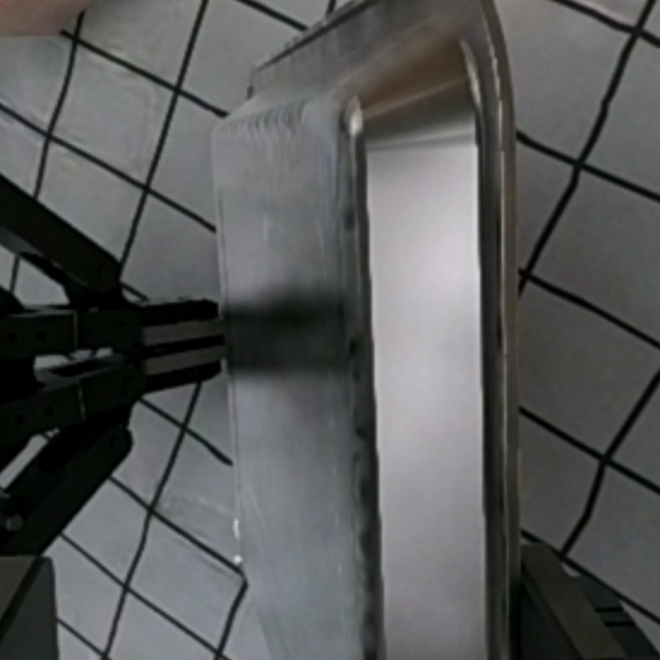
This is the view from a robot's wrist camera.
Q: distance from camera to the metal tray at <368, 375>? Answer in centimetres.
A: 14.3 centimetres.
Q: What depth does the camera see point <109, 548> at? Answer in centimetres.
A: 42.8 centimetres.
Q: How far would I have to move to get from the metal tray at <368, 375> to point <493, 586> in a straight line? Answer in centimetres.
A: 3.2 centimetres.
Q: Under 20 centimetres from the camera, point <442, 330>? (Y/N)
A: Y.
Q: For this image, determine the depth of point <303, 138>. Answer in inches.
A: 6.6 inches.
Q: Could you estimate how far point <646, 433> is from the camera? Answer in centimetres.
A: 31.4 centimetres.
